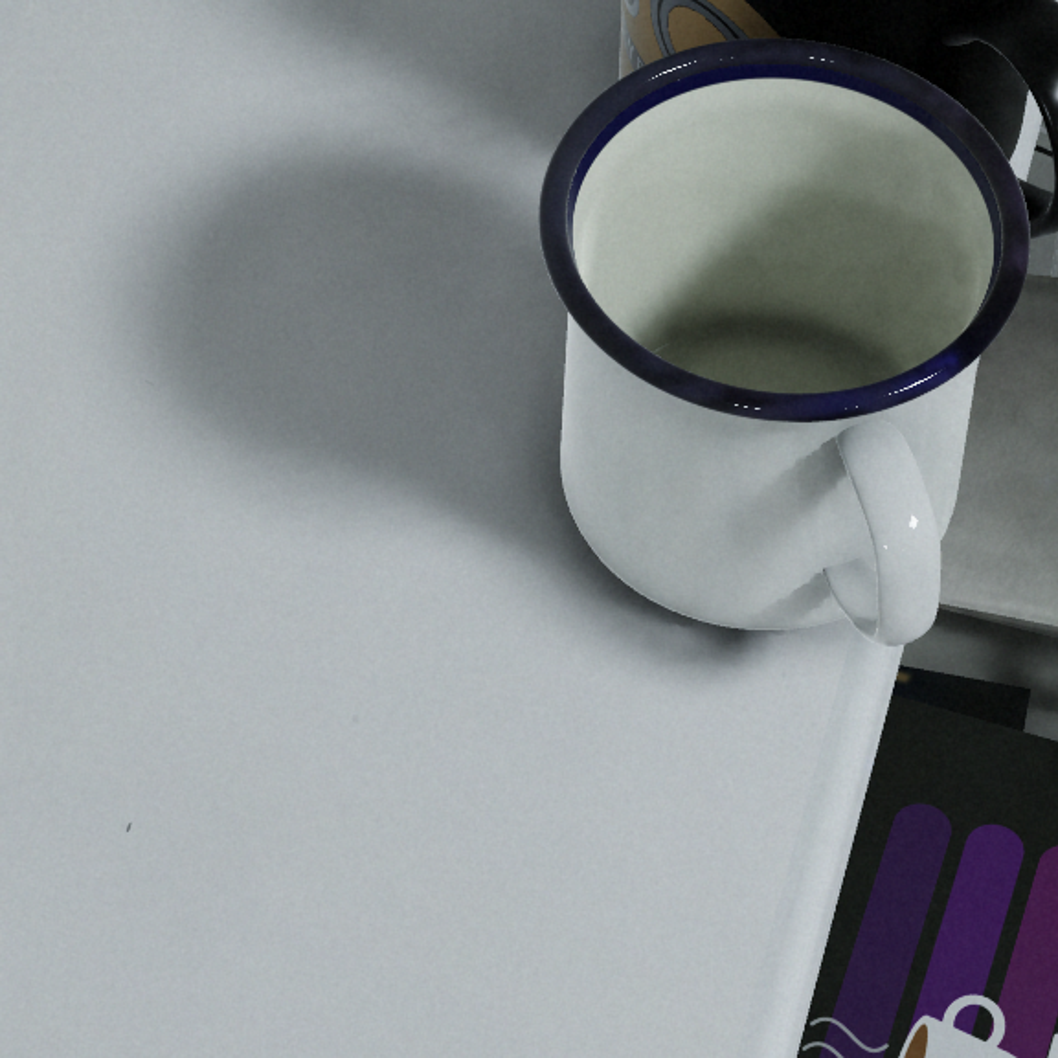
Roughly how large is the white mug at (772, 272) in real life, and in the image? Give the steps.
Real span ~ 11.5 cm
Opposite edges: (681, 614), (834, 44)
Span in pixels = sqrt((834 - 681)**2 + (614 - 44)**2) = 590 px
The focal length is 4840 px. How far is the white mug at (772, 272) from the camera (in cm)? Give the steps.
Depth = focal length * real span / span in pixels = 4840 * 11.5 / 590 = 94.3 cm
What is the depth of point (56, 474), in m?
0.974
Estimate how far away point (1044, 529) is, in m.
1.195
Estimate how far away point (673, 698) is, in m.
0.950
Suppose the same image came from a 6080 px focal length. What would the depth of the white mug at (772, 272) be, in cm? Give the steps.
Depth = focal length * real span / span in pixels = 6080 * 11.5 / 590 = 118.5 cm
